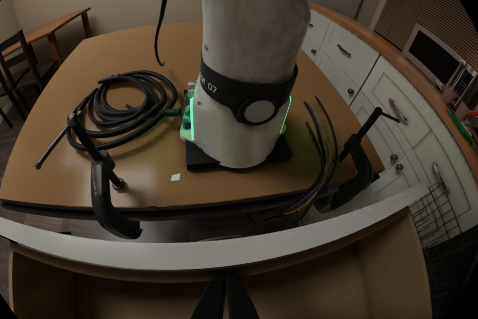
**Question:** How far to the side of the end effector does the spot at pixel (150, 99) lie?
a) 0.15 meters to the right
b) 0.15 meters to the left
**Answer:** b

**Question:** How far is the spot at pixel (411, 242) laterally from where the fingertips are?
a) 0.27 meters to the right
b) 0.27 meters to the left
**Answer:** a

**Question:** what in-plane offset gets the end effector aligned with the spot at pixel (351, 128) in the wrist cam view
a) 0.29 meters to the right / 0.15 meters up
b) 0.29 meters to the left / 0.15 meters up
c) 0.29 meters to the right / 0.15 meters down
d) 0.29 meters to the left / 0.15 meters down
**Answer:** a

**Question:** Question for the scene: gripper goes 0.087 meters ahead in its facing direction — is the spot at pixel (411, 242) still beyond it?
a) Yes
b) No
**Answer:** b

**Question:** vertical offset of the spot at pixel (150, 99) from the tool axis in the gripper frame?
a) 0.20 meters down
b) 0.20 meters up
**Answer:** b

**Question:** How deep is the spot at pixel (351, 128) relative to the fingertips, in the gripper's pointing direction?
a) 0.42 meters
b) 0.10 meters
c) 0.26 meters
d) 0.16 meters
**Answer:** c

